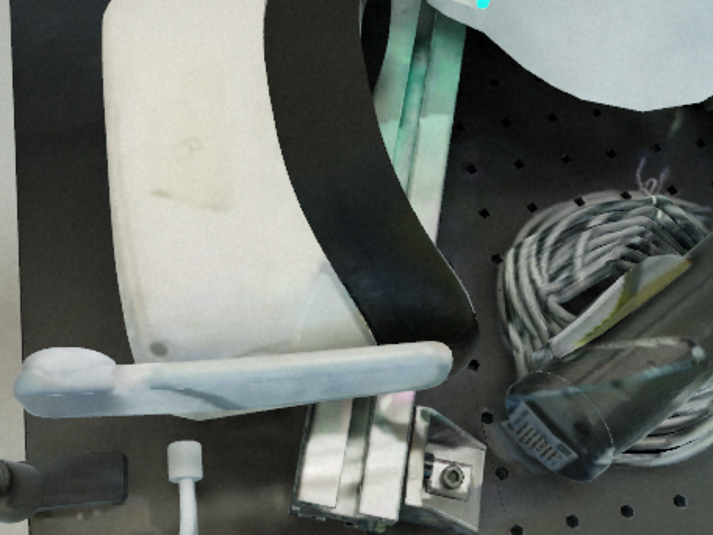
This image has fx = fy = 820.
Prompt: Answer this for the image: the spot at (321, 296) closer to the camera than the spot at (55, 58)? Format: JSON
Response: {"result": true}

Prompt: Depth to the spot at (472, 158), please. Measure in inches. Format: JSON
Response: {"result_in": 16.7}

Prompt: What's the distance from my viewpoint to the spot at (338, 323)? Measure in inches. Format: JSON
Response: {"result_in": 10.0}

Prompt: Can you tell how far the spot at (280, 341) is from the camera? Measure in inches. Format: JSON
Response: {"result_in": 10.0}

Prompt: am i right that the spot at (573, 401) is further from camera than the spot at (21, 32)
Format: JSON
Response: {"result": false}

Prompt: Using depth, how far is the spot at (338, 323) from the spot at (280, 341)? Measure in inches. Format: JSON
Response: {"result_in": 0.7}

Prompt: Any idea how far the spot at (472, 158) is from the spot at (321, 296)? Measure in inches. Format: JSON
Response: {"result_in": 7.7}

